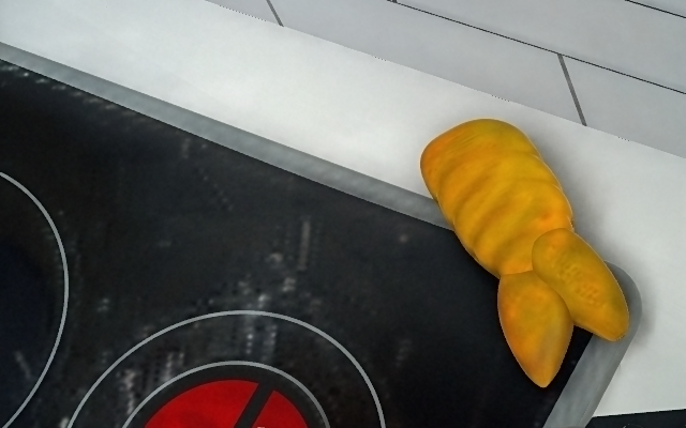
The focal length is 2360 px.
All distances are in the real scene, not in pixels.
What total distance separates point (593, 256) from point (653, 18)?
0.227 feet

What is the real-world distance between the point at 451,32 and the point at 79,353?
133 millimetres

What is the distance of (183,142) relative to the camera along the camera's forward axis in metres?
0.67

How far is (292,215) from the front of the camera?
645mm

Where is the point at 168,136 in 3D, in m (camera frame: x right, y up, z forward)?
(-0.049, 0.022, 0.669)

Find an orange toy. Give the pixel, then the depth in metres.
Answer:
[539, 263], 0.604 metres

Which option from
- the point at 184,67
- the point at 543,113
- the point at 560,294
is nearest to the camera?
the point at 560,294

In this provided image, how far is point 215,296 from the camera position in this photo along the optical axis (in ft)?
2.09

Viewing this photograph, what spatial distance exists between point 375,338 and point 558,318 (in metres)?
0.05

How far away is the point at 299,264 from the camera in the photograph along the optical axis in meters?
0.64

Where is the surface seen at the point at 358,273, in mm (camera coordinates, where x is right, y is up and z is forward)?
(4, -16, 630)

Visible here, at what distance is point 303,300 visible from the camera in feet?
2.07

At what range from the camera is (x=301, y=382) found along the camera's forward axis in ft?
2.03

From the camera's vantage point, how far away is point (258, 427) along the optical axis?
614 mm

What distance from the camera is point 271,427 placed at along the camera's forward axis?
24.15 inches

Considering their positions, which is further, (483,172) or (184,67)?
(184,67)

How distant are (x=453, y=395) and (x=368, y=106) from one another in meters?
0.10

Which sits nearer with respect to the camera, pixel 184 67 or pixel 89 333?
pixel 89 333
